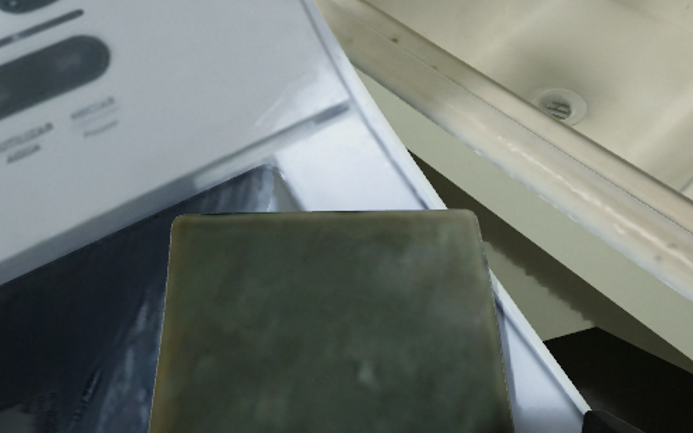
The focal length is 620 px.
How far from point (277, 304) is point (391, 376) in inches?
1.21

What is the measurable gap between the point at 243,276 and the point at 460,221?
0.182 feet

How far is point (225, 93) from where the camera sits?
0.653ft

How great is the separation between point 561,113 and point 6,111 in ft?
1.939

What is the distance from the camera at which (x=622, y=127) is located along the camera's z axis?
647 mm

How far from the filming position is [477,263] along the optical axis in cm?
15.0

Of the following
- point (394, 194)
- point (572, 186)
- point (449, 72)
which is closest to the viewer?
point (394, 194)

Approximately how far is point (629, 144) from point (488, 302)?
55.7 cm

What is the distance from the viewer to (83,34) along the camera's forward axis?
0.200 m

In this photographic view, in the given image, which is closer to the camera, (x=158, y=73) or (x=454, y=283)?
(x=454, y=283)

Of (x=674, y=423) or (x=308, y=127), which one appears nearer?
(x=308, y=127)

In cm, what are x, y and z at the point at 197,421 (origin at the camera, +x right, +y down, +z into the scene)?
(-3.2, 4.4, 13.1)

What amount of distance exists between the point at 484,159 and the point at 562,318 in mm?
181

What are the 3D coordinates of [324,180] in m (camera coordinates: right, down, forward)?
(-0.007, -0.011, 0.190)

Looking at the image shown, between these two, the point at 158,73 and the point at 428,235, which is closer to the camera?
the point at 428,235

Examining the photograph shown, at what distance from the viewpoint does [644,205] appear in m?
0.269

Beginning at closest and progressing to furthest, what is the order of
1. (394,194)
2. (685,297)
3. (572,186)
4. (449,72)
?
(394,194) < (685,297) < (572,186) < (449,72)

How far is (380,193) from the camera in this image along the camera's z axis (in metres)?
0.189

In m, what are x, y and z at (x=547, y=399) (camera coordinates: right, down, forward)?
(0.051, 0.047, 0.161)

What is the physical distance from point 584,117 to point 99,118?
1.883 feet

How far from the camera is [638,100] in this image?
66.5cm

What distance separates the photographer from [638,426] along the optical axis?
1.128 m

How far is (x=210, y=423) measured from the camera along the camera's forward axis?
5.16 inches
